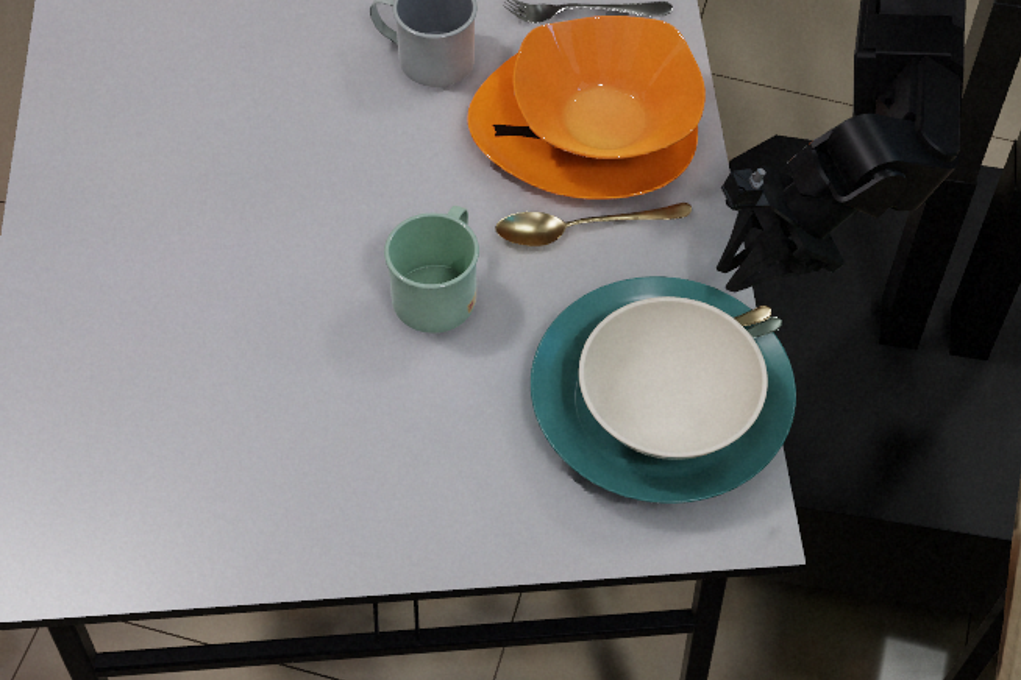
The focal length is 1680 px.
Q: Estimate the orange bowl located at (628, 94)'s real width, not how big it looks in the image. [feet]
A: 0.6 feet or so.
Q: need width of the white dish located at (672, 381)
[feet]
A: My estimate is 0.5 feet.
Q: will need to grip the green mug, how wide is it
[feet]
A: roughly 0.3 feet
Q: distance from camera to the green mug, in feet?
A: I'd estimate 5.1 feet.
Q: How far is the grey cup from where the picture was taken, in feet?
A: Around 6.0 feet.
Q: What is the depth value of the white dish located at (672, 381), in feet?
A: Roughly 5.2 feet.
